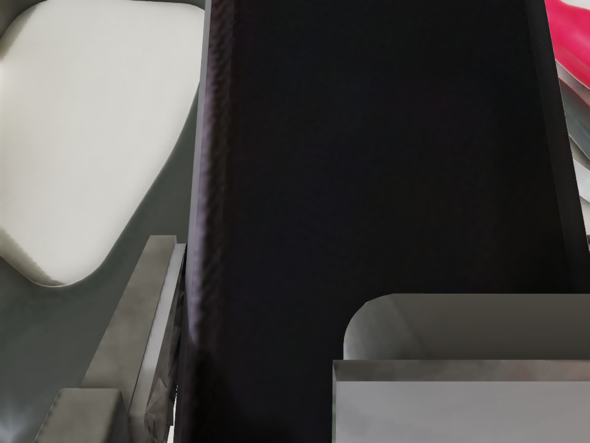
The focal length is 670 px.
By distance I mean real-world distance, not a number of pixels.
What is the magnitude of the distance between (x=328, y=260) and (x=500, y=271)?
26 mm

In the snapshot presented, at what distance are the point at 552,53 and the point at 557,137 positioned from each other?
0.017 meters

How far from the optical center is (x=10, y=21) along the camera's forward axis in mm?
319

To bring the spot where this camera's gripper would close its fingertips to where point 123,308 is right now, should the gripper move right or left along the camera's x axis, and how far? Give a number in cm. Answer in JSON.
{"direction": "left", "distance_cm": 4.0}

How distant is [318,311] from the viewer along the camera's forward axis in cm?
9.8

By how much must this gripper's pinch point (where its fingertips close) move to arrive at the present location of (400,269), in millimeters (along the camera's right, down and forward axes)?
(1, -2, -17)

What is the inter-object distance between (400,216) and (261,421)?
0.037 m

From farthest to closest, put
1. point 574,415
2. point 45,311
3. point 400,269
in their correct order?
1. point 45,311
2. point 400,269
3. point 574,415

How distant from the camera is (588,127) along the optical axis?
12.05 inches

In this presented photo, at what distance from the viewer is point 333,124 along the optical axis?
110 mm

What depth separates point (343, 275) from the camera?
3.94 inches

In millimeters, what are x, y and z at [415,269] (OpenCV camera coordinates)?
(18, 7, 100)

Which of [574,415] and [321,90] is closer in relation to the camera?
[574,415]

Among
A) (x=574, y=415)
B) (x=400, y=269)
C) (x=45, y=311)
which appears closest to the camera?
(x=574, y=415)

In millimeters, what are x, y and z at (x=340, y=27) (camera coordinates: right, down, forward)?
(8, -34, 117)

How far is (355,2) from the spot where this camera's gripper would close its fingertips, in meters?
0.049

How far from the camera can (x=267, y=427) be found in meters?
0.092

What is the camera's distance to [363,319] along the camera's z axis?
36mm

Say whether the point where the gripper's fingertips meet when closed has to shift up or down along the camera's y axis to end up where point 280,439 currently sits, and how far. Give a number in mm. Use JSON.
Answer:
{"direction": "down", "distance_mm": 20}

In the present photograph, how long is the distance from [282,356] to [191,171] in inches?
7.50

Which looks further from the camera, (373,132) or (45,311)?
(45,311)

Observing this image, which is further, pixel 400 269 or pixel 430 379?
pixel 400 269

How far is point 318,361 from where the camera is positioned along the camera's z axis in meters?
0.095

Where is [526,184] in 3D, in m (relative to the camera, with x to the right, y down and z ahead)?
(0.036, -0.006, 0.105)

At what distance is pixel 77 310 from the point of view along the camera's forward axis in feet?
0.826

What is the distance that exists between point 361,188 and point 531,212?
0.086ft
